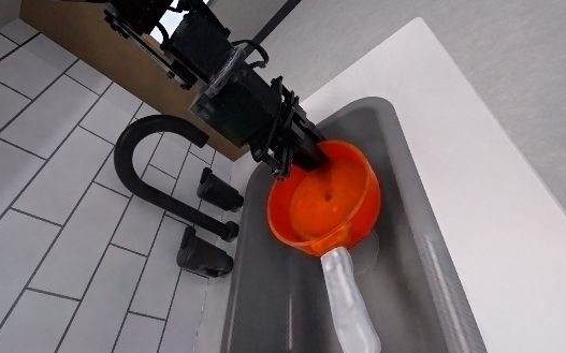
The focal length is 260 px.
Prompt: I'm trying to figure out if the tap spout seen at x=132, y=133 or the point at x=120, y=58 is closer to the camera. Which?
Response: The tap spout seen at x=132, y=133 is nearer the lens.

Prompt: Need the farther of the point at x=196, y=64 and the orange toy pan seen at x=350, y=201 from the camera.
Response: The orange toy pan seen at x=350, y=201 is further away.

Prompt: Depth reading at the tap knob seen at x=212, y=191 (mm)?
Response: Its depth is about 274 mm.

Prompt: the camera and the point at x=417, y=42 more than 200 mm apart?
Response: yes

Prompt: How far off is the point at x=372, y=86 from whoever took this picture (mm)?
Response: Roughly 254 mm.

